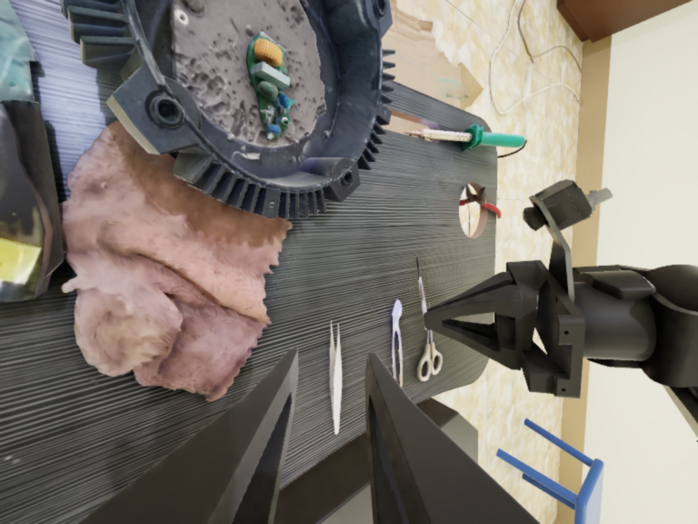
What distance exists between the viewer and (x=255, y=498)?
76 mm

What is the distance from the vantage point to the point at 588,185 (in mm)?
1470

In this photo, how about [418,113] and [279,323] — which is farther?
[418,113]

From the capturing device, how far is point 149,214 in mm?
160

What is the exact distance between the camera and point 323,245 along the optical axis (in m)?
0.246

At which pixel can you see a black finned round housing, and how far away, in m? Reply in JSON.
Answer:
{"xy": [217, 134], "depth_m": 0.165}

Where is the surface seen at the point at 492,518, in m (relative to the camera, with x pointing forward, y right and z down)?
(0.041, 0.021, 0.038)

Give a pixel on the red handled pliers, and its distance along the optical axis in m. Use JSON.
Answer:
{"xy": [479, 200], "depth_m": 0.400}

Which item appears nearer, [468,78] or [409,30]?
[409,30]

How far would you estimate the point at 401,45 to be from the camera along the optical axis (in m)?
0.634

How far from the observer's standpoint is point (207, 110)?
0.510 ft

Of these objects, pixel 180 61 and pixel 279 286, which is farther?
pixel 279 286

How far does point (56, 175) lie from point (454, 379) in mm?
452

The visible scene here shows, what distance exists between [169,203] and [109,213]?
30mm

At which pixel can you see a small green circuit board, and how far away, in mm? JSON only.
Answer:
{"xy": [268, 75], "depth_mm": 163}

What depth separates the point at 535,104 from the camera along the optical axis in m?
1.122

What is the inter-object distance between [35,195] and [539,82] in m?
1.532

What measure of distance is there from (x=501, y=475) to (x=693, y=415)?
132.2 cm

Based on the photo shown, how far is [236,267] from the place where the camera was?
0.630 feet

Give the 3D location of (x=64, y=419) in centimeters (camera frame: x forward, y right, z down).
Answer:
(15.2, -15.6, 8.7)

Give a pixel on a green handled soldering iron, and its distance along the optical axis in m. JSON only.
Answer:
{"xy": [473, 132], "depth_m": 0.349}

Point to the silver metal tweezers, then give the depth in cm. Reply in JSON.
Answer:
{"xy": [334, 398], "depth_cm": 25.9}
